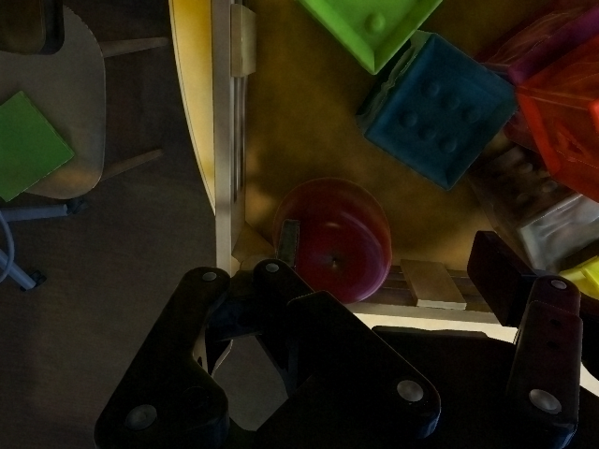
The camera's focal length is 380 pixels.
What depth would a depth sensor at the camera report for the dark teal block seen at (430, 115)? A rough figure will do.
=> 0.18 meters
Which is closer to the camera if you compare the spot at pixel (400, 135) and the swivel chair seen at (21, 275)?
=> the spot at pixel (400, 135)
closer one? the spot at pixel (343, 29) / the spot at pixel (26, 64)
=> the spot at pixel (343, 29)
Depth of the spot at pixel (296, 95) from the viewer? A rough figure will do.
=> 0.23 meters
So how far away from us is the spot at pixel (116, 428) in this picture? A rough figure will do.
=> 0.07 meters
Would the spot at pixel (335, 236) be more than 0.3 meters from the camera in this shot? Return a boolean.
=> false
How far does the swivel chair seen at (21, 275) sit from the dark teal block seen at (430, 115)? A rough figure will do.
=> 1.72 meters
